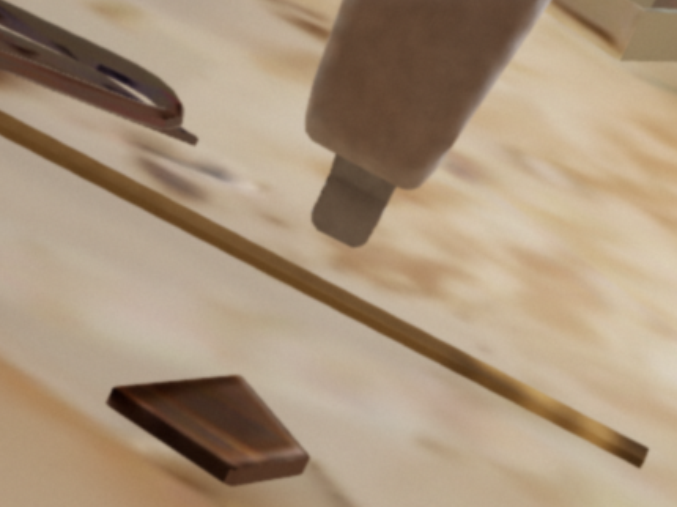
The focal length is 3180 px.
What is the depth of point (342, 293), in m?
0.95
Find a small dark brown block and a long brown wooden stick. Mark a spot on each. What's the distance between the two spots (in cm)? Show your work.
Small dark brown block: at (197, 422), depth ≈ 84.4 cm
Long brown wooden stick: at (229, 244), depth ≈ 94.4 cm
Offset across the image ≈ 5.8 cm
Depth offset = 94.4 - 84.4 = 10.0 cm
Straight-line distance = √(offset across the image² + depth offset²) = √(5.8² + 10.0²) = 11.6 cm
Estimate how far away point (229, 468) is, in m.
0.83
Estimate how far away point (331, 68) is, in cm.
81.1
